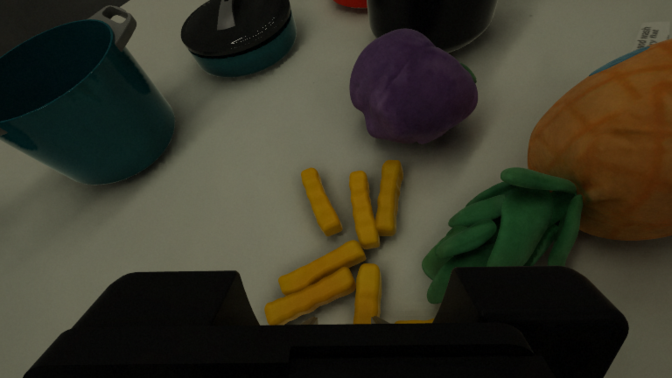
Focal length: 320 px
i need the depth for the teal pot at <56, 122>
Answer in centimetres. 20.9
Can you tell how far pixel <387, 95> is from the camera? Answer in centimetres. 19.2
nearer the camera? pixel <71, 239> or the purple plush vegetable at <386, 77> purple plush vegetable at <386, 77>
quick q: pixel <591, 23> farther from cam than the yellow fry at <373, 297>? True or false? True.
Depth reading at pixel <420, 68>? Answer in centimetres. 18.6
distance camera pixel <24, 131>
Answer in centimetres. 20.7
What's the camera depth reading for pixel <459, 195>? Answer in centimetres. 20.3
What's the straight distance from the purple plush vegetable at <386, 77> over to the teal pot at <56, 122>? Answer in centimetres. 21.5
